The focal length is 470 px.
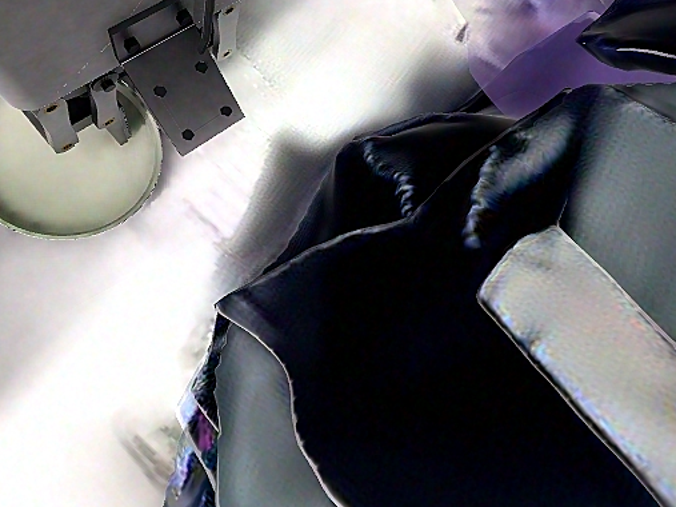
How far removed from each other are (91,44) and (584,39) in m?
0.151

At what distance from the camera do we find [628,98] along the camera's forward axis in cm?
15.3

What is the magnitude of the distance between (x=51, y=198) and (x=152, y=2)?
0.170 m

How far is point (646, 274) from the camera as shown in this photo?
5.62 inches

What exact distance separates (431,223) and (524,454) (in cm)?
7.9

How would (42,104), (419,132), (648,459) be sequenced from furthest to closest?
(419,132) > (42,104) > (648,459)

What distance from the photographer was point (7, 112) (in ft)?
0.808

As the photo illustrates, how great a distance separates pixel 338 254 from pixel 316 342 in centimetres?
3.3

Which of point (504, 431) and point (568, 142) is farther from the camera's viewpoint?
point (568, 142)

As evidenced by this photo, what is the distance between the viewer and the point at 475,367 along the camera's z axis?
129 mm

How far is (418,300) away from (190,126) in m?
0.097

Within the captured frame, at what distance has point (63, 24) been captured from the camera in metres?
0.114

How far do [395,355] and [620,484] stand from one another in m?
0.063

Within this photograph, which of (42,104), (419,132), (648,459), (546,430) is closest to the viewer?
(648,459)

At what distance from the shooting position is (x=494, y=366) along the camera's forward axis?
0.128m

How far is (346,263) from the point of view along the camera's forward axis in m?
0.171

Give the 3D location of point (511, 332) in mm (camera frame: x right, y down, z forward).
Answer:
(45, 20, 120)

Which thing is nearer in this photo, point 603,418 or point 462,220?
point 603,418

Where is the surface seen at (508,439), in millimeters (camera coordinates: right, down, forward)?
(44, 48, 120)

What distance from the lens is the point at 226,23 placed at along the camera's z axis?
7.48 inches

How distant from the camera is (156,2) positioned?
0.133 meters

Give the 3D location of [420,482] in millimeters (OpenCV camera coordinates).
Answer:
(22, 61, 124)

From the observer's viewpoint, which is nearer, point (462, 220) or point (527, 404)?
point (527, 404)
